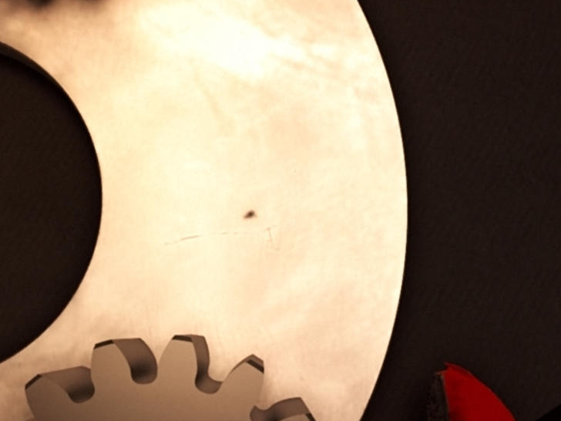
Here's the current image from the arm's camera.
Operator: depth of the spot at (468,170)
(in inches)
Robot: It's 5.5 inches away.
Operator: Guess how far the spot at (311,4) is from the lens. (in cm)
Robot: Maybe 13.3 centimetres.
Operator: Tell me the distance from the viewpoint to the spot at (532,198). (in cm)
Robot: Somewhere near 13.8 centimetres.
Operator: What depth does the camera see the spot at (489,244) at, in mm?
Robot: Close to 137 millimetres.
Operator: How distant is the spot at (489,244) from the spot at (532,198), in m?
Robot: 0.010 metres
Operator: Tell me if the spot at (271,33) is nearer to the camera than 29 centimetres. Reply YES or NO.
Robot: YES.
